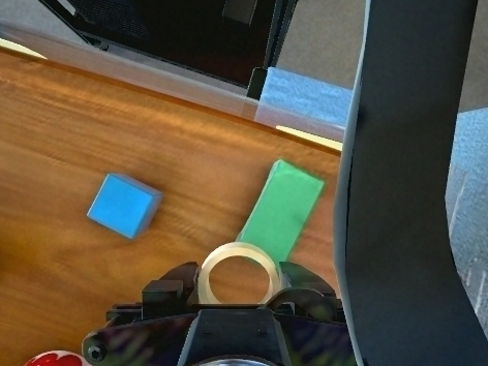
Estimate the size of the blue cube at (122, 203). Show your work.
Actual size: about 3.7 cm
Endpoints: (99, 192), (151, 218)
Size in the image = sqrt((151 - 99)^2 + (218 - 192)^2) = 58 px
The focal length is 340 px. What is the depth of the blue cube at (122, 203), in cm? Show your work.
Distance = focal length * actual size / size in the image = 340 * 3.7 / 58 = 21.7 cm
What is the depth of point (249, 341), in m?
0.094
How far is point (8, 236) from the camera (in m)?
0.231
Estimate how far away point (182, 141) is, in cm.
23.1
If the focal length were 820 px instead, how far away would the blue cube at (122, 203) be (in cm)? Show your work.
Distance = focal length * actual size / size in the image = 820 * 3.7 / 58 = 52.3 cm
